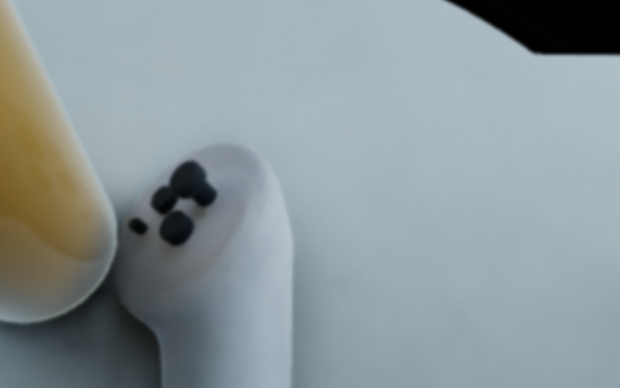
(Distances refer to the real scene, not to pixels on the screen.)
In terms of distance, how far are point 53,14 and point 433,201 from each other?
0.197 m

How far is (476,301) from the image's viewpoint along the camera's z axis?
0.176 m

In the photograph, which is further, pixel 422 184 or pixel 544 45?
pixel 422 184

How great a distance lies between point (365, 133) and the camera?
0.197 metres

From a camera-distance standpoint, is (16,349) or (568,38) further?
(16,349)

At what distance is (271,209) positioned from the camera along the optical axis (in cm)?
11.5

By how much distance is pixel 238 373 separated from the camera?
10.1cm

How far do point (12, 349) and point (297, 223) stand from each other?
0.392 feet

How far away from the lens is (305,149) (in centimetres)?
18.6

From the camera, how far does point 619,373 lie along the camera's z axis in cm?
17.8

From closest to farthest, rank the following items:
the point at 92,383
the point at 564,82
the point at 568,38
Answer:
the point at 568,38 < the point at 92,383 < the point at 564,82

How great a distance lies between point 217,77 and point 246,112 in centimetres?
2.3

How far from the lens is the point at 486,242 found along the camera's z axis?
0.617 feet

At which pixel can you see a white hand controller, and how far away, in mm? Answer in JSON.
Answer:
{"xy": [197, 234], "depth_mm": 118}

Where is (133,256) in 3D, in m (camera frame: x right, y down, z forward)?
(-0.062, 0.021, 0.129)

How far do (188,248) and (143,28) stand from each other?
5.22 inches

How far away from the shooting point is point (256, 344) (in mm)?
105

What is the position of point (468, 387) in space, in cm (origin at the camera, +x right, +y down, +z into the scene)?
(5.1, 6.9, 16.0)
